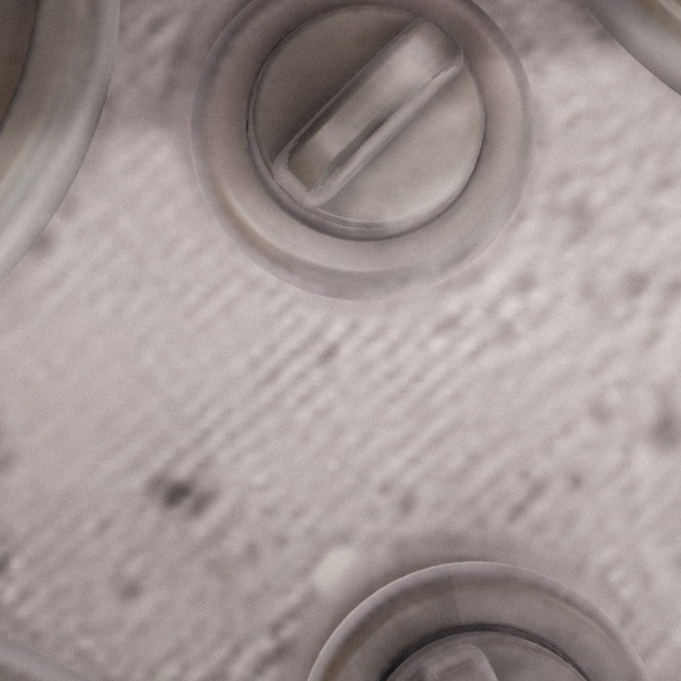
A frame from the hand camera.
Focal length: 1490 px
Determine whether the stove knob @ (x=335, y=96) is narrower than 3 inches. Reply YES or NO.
YES
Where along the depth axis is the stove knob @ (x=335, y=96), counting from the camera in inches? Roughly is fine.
9 inches
